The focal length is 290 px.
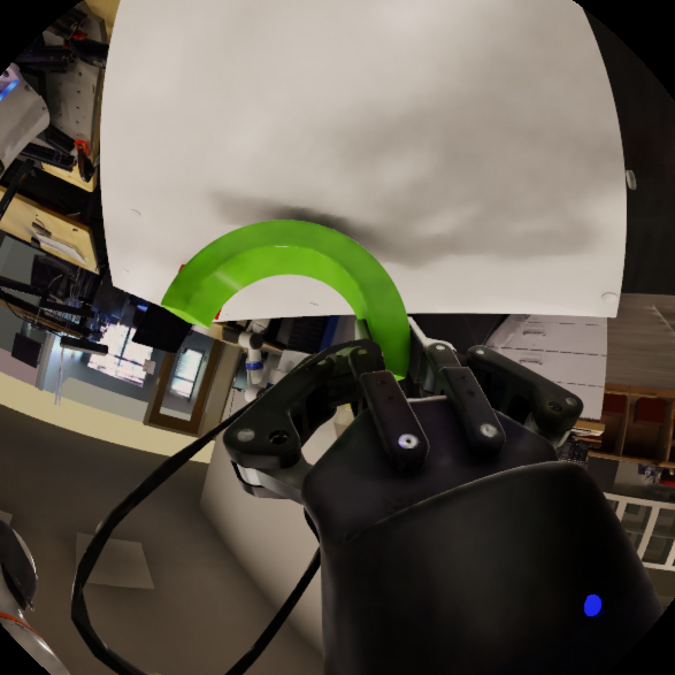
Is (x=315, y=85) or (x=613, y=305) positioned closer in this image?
(x=315, y=85)

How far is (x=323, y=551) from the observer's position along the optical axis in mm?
54

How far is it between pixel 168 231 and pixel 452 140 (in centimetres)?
25.6

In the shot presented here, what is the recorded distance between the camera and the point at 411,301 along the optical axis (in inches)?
10.04

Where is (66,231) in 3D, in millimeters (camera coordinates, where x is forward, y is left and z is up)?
(818, 1151, 472)

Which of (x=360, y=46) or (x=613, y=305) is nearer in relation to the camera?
(x=360, y=46)

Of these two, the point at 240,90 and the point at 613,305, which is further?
the point at 613,305

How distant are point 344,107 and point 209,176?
0.326 ft

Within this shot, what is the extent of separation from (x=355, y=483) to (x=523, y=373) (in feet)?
0.279

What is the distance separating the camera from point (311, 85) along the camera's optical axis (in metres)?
0.080

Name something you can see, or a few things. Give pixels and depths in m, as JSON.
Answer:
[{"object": "green arch block", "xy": [284, 248], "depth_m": 0.162}]

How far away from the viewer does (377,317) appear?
151 millimetres

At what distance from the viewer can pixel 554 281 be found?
5.66 inches

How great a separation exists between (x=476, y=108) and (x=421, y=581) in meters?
0.124

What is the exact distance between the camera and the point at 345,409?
2.010 m

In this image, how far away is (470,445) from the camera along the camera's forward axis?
0.075m

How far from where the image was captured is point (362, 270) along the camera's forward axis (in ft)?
0.514

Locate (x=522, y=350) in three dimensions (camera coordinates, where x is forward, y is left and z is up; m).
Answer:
(1.232, -0.898, -0.053)
